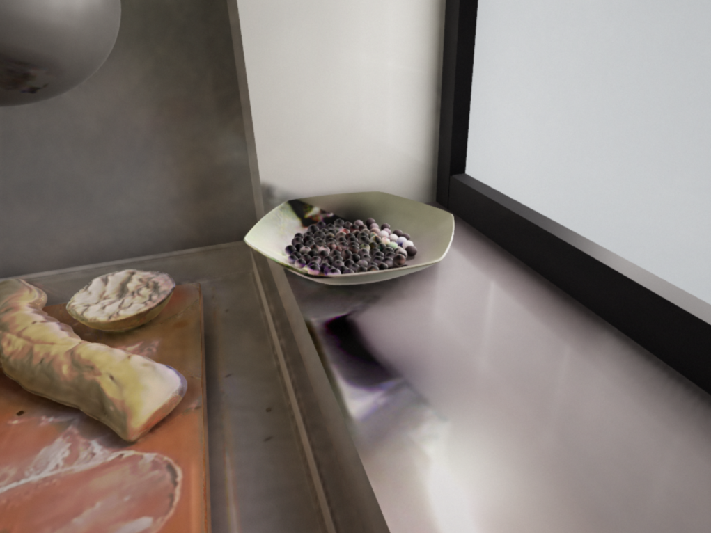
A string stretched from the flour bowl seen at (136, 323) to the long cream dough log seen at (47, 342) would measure 8.6 centimetres.
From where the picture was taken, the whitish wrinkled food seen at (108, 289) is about 57.2 centimetres away.
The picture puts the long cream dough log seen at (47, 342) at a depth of 46.5 centimetres.
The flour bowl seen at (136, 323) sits 52.8 centimetres from the camera.
